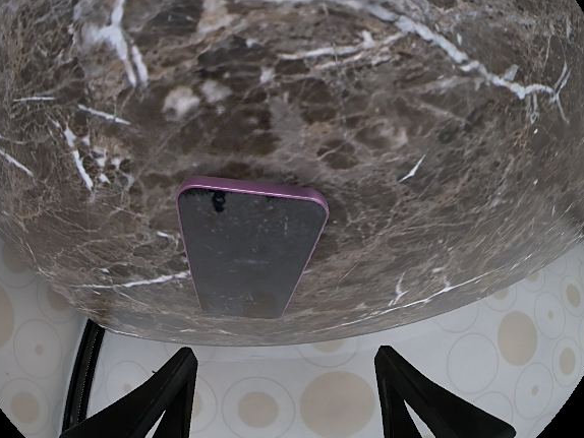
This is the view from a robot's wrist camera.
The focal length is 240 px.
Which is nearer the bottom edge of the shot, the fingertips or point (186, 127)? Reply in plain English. The fingertips are closer to the bottom edge than point (186, 127).
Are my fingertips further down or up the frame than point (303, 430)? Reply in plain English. In the frame, the fingertips appear further up.
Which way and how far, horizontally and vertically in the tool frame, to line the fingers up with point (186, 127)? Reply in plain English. To center point (186, 127) on the tool axis, the gripper moves 41 mm left and 107 mm up.
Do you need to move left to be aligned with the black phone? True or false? true
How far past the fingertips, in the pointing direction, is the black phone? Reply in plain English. Roughly 44 mm ahead of the tips.
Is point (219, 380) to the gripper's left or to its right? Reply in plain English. Easy: left.
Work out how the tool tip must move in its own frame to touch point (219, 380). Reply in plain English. Move 95 mm left, 243 mm down and 115 mm forward.
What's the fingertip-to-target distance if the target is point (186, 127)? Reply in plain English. My estimate: 118 mm.
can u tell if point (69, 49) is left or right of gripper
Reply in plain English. left
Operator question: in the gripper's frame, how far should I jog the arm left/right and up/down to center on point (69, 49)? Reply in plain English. To center point (69, 49) on the tool axis, the gripper moves 92 mm left and 148 mm up.
